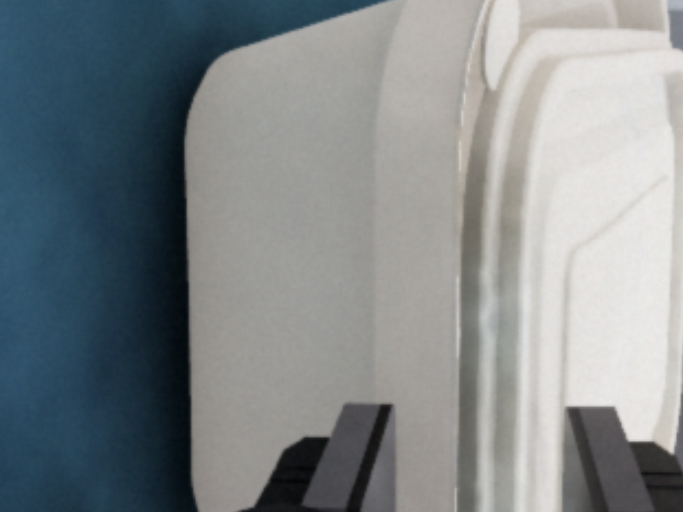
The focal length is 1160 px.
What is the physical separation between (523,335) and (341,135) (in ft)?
0.137

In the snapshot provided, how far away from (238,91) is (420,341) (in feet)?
0.181

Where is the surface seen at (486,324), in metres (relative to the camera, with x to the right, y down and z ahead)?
(0.022, 0.010, 0.176)

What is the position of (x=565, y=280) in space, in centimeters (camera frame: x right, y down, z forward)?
(4.0, 0.4, 20.6)

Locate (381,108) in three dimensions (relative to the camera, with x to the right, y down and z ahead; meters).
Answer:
(0.006, -0.022, 0.171)

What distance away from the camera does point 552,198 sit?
0.196 meters

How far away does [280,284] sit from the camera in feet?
0.639

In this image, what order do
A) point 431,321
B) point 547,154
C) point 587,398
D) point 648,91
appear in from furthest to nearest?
point 648,91 → point 587,398 → point 547,154 → point 431,321

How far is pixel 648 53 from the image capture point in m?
0.259

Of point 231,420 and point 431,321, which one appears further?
point 231,420

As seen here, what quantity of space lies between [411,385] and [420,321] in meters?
0.010

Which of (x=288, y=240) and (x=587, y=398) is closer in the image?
(x=288, y=240)

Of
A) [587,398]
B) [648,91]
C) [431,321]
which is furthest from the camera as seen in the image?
[648,91]

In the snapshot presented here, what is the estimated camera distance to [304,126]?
186 mm

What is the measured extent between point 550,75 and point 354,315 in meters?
0.049

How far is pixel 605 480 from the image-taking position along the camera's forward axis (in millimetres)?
133

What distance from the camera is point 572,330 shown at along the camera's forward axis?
0.684 ft

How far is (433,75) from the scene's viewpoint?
16.8 cm

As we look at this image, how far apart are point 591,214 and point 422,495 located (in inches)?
2.89

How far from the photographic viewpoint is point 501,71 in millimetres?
180

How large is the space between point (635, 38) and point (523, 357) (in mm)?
118

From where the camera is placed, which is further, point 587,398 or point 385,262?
point 587,398

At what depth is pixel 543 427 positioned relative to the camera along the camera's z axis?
0.663ft
